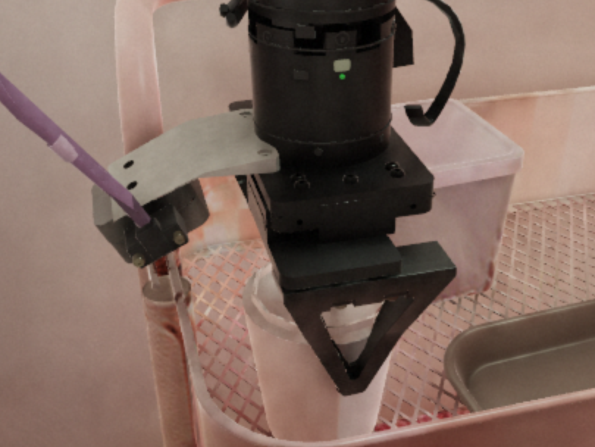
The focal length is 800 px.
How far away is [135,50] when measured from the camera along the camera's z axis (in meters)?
0.404

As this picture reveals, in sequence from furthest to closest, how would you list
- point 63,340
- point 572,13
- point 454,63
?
1. point 63,340
2. point 572,13
3. point 454,63

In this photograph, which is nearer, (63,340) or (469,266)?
(469,266)

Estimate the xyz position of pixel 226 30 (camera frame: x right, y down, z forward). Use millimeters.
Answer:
(-48, -132, 563)

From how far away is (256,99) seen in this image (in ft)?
1.057

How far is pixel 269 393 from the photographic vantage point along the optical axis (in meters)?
0.388

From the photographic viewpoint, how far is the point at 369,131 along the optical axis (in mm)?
317

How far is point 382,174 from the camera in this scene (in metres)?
0.312

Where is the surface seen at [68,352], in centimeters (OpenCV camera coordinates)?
(-19.2, 10.8, 68.0)

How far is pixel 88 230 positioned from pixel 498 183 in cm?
31.8

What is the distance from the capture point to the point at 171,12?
55.2 centimetres

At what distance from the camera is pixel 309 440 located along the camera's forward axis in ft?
1.286

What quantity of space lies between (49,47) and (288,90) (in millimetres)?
302

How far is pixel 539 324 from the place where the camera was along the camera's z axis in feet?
1.539

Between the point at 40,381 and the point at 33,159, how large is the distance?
0.209 metres

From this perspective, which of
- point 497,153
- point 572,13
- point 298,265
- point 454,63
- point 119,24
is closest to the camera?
point 298,265

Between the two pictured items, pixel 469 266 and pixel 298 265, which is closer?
pixel 298 265

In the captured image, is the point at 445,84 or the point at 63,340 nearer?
the point at 445,84

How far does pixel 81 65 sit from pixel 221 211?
0.135 meters

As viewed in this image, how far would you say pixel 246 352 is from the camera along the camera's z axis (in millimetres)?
709

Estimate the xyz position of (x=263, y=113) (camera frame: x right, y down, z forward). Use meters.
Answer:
(-0.013, -0.043, 0.320)

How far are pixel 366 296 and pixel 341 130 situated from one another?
0.064 metres

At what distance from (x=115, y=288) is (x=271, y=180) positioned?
378mm
